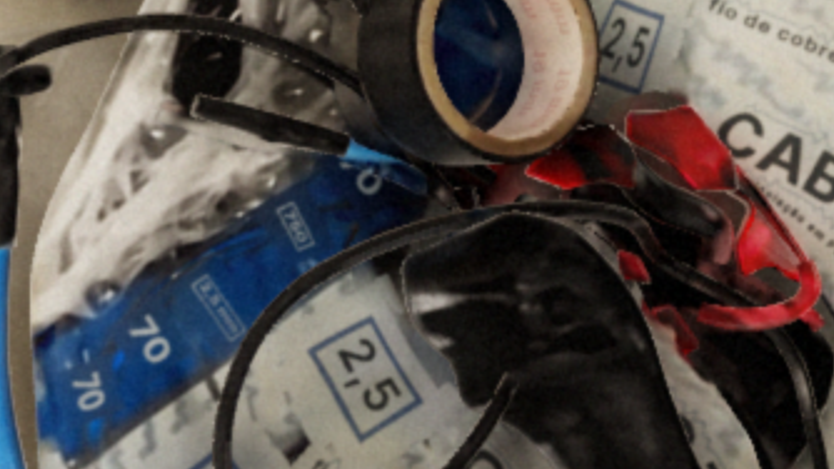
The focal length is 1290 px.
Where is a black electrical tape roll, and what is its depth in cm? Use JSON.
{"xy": [523, 133], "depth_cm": 22.8}
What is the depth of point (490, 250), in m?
0.207
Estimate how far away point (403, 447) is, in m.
0.241
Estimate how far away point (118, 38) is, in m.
0.271
